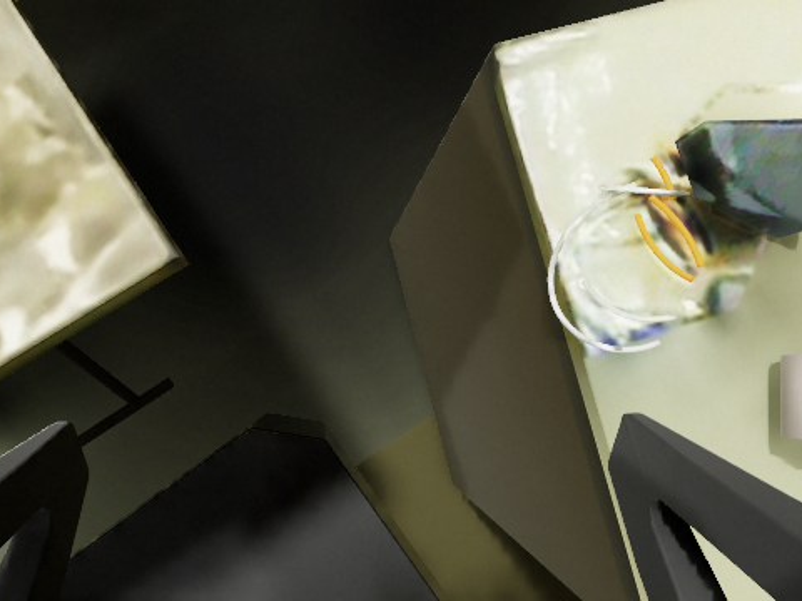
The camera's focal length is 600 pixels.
[INFO] lateral move to align with the white cable near x=550, y=281: Right: 13.0 centimetres
[INFO] forward reach from the gripper tips to the white cable near x=550, y=281: 23.5 centimetres
[INFO] lateral correction for the dark grey block near x=787, y=191: Right
[INFO] the dark grey block near x=787, y=191 ahead of fingertips along the tool axis: 24.4 centimetres
[INFO] claw tip to the surface at x=796, y=386 distance: 33.0 centimetres
